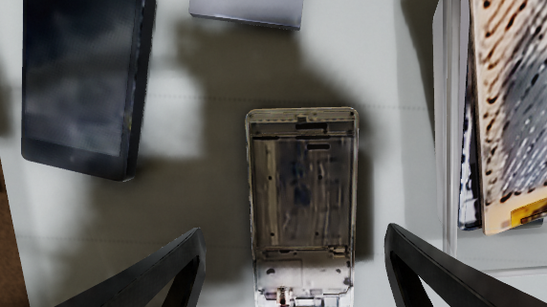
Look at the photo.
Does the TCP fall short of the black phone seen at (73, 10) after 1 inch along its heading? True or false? true
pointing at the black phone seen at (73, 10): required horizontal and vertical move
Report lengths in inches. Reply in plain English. Correction is 4.3 inches left and 3.7 inches up.
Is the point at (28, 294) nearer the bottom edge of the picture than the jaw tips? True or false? True.
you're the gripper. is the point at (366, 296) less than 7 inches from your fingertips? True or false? true
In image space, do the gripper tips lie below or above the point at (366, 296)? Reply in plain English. In the photo, the gripper tips are above the point at (366, 296).
